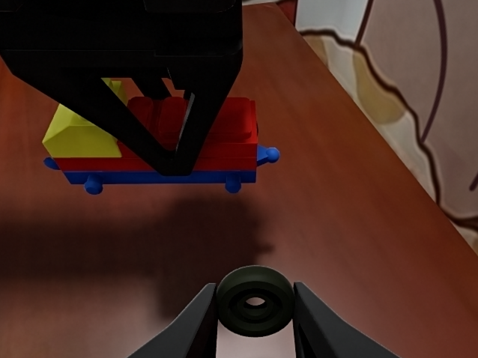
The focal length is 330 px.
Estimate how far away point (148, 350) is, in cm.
6.7
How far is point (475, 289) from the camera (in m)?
0.25
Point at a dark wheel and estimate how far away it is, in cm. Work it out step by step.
Pixel: (231, 308)
Edge pixels: (215, 301), (295, 301)
Apparent size = 295 - 215 = 80 px
Real size ≈ 2.7 cm
Distance from the camera = focal length × real size / apparent size = 330 × 2.7 / 80 = 11.1 cm
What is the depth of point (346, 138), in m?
0.33
